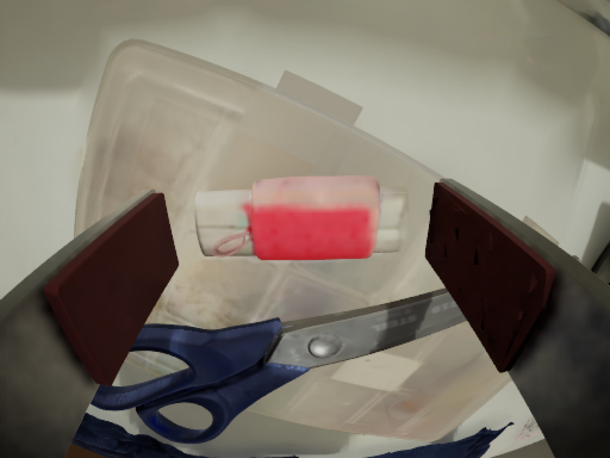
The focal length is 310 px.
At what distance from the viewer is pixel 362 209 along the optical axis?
6.9cm

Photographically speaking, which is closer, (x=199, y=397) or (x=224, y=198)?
(x=224, y=198)

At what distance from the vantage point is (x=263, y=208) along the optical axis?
69mm

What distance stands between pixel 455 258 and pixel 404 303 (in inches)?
1.05

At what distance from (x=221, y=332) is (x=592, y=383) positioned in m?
0.089

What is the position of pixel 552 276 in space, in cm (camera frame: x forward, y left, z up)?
(3.3, -3.4, -0.7)

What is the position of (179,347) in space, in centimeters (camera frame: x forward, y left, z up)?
(8.4, 3.9, -3.7)

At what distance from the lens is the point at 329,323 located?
0.083 meters

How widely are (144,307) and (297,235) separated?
38 mm

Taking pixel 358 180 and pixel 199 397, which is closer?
pixel 358 180

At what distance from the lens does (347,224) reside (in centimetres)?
7.0

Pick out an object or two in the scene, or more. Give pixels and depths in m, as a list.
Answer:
- blue handled scissors (211, 356): 0.085 m

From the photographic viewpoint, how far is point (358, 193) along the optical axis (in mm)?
69

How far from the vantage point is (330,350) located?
0.279 ft

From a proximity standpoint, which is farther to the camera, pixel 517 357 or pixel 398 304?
pixel 398 304

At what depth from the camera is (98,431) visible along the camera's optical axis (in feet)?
0.563

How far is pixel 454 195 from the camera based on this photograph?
6.1 cm

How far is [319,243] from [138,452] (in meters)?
0.272
